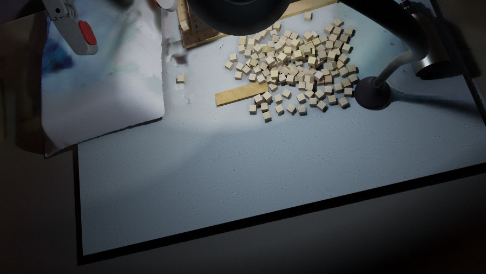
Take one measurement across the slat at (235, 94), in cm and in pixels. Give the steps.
Physical span ≈ 8.1 cm
Edge pixels: (215, 100), (267, 86)
Span in the image = √((267 − 215)² + (100 − 86)²) = 54 px
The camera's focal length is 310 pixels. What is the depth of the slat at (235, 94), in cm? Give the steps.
Depth = focal length × physical span ÷ span in the image = 310 × 8.1 ÷ 54 = 46.5 cm
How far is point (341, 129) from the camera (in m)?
0.436
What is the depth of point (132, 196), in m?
0.466
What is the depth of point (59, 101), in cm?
48.5
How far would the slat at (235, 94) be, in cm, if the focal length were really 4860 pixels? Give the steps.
Depth = focal length × physical span ÷ span in the image = 4860 × 8.1 ÷ 54 = 729.0 cm
